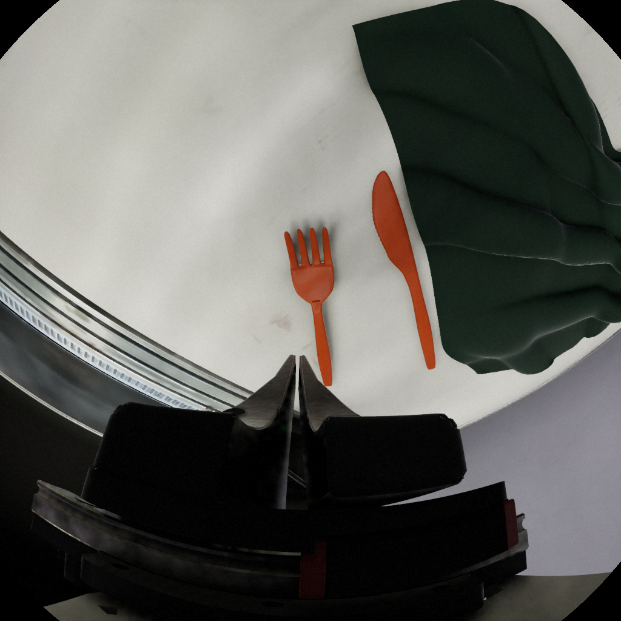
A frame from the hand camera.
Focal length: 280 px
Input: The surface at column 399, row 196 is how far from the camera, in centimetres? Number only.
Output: 14.0
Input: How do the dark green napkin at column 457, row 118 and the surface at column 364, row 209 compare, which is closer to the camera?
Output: dark green napkin at column 457, row 118
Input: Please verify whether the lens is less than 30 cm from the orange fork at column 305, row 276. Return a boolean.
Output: true
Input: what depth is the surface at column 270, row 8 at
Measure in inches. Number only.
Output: 2.7
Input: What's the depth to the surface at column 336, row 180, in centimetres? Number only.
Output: 13.5
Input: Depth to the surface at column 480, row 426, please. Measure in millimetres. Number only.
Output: 443
